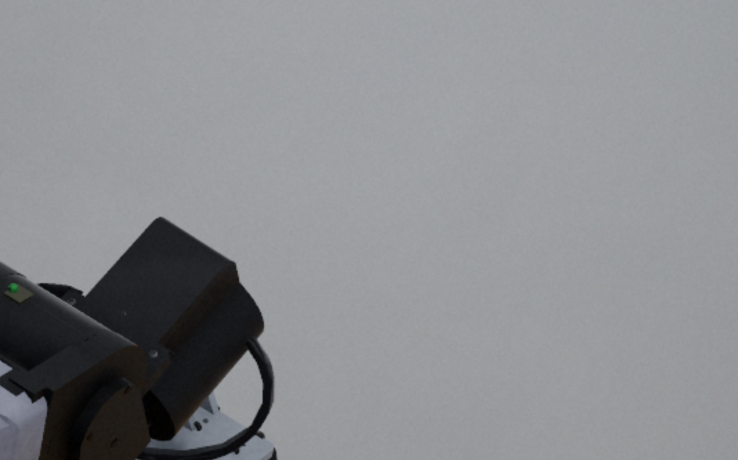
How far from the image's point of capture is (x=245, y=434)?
3.678ft

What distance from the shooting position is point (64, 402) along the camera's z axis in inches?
38.61

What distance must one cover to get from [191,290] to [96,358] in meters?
0.091

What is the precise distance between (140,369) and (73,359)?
0.042 meters

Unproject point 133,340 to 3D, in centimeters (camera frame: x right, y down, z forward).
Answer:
(-8.9, 4.2, 106.4)

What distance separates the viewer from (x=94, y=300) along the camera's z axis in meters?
1.074

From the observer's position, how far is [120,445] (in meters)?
1.026

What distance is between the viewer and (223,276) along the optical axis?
3.563ft

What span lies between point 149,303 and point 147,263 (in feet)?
0.060

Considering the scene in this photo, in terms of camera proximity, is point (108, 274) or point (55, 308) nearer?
point (55, 308)

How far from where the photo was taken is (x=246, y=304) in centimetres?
110.3

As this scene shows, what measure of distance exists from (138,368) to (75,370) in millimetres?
44

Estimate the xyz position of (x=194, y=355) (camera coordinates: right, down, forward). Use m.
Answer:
(-0.068, 0.049, 1.089)

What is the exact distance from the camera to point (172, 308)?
3.513ft

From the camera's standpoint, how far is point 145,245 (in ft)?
3.566

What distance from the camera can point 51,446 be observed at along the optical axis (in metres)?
0.990

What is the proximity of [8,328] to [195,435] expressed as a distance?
19.8 centimetres

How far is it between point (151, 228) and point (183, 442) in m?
0.125

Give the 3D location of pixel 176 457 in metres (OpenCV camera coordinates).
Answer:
(-0.077, 0.092, 1.127)
